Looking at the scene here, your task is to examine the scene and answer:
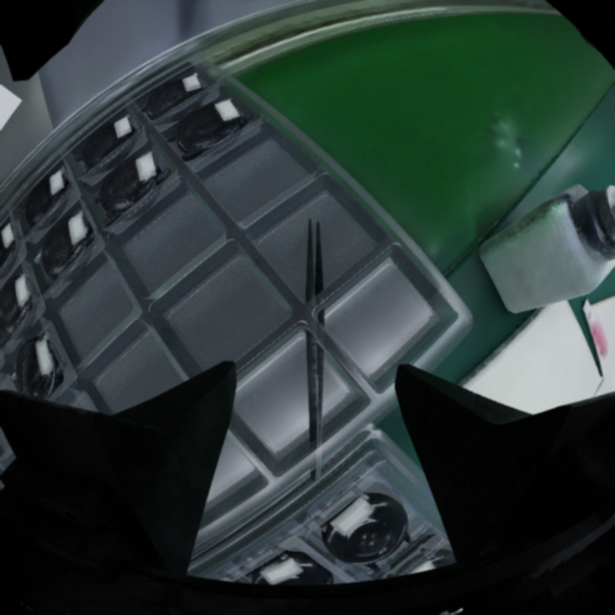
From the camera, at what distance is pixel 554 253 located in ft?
0.384

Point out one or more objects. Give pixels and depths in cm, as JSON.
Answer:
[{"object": "tweezers", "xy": [314, 416], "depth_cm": 13.6}, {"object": "watch", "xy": [381, 513], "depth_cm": 12.2}, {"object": "white dispenser bottle", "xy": [530, 258], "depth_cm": 13.6}]

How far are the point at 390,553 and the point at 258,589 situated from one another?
132mm

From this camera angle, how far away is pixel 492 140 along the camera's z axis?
8.38 inches

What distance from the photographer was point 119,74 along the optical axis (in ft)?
0.517

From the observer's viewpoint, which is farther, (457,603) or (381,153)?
(381,153)

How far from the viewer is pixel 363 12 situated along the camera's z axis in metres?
0.233

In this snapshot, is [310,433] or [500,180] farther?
[500,180]

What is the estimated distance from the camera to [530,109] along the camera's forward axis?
22.8 centimetres

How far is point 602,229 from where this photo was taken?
9.2cm

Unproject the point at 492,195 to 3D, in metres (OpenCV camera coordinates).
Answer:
(0.148, -0.090, 0.202)

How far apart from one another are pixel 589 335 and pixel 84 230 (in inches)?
14.98

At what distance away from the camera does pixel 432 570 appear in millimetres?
34

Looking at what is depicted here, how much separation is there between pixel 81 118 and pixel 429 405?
26.8 centimetres

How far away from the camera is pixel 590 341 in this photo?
17.6 cm

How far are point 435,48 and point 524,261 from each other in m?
0.287

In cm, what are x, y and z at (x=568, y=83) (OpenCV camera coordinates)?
(41.1, -35.3, 25.5)

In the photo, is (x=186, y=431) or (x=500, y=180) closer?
(x=186, y=431)
